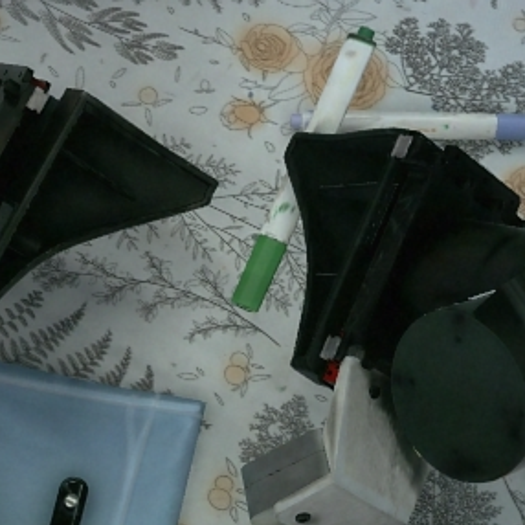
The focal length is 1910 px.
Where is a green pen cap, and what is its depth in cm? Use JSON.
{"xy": [257, 287], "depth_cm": 78.3}
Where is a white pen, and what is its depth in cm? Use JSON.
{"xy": [358, 59], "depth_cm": 78.9}
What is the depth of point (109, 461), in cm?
87.2
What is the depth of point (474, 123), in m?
0.912
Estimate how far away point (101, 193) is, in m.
0.775
